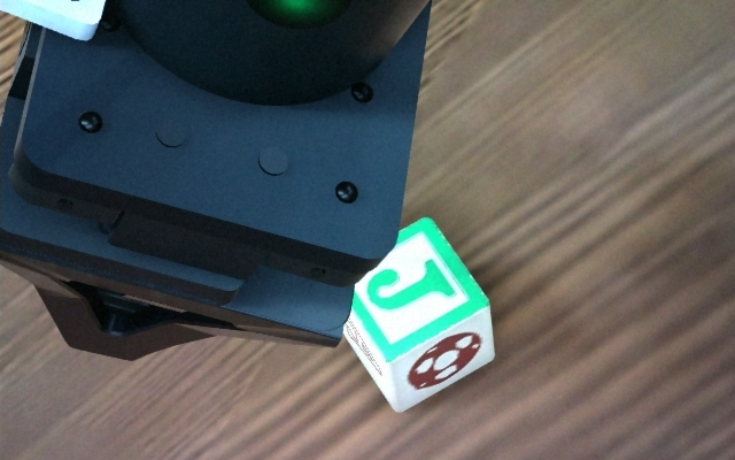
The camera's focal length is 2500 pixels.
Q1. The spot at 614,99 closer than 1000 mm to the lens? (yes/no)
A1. Yes.

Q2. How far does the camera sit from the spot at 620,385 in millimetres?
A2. 624

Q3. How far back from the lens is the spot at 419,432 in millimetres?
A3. 623

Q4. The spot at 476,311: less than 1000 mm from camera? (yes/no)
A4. Yes.

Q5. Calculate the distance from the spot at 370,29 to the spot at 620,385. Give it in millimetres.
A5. 238

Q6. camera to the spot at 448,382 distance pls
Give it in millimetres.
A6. 626

